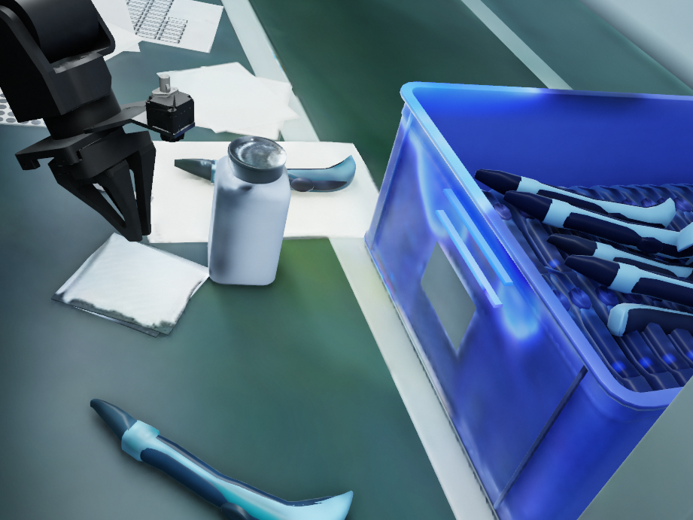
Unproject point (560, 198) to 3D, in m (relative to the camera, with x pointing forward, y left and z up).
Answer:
(0.638, -0.194, 0.056)

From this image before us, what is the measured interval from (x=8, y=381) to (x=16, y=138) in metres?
0.32

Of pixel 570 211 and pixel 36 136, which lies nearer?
pixel 570 211

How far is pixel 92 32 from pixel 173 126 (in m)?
0.11

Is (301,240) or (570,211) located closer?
(570,211)

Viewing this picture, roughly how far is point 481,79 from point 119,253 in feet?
2.25

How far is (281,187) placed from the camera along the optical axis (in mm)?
590

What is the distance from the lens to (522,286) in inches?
18.48

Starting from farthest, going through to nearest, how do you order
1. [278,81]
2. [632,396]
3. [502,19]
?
[502,19]
[278,81]
[632,396]

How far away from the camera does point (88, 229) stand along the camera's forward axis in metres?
0.66

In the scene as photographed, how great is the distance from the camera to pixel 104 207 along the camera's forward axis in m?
0.59

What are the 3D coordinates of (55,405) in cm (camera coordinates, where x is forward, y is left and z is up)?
(51.4, 21.0, -10.5)

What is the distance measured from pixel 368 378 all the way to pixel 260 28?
0.67m

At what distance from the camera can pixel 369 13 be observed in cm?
121.3

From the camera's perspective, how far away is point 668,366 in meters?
0.54

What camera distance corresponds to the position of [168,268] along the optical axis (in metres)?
0.64

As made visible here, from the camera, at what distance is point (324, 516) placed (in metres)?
0.47
